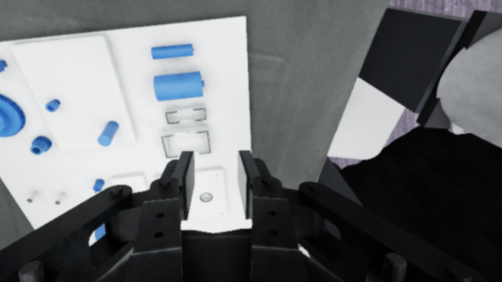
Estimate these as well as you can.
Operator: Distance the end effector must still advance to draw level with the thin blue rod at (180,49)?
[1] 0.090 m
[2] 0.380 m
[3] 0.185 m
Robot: 3
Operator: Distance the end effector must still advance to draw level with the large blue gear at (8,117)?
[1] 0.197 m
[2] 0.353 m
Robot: 1
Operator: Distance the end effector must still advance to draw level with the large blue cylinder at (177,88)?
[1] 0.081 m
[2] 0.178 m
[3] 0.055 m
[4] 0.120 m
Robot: 2
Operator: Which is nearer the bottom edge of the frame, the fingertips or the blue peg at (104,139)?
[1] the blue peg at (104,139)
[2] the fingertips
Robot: 2
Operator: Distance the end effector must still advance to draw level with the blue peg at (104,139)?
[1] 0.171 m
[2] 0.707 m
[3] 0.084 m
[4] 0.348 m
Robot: 1
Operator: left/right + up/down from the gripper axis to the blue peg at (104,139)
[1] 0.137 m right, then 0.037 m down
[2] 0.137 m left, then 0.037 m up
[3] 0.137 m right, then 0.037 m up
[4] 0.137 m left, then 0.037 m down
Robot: 4
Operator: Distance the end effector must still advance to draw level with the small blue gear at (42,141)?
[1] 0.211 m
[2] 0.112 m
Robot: 1
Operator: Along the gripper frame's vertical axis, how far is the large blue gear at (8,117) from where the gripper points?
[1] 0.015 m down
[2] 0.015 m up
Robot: 1
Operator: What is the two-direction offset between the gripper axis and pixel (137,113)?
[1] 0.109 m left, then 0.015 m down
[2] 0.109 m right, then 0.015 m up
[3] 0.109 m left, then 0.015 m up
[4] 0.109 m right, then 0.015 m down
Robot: 1
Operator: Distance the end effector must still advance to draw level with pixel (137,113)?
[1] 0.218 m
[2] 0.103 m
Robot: 1
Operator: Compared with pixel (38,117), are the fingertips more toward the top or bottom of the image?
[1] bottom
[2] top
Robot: 1
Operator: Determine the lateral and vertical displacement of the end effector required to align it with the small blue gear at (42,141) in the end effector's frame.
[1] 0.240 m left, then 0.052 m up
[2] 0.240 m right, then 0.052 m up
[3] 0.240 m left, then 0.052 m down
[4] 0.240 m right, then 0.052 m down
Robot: 3
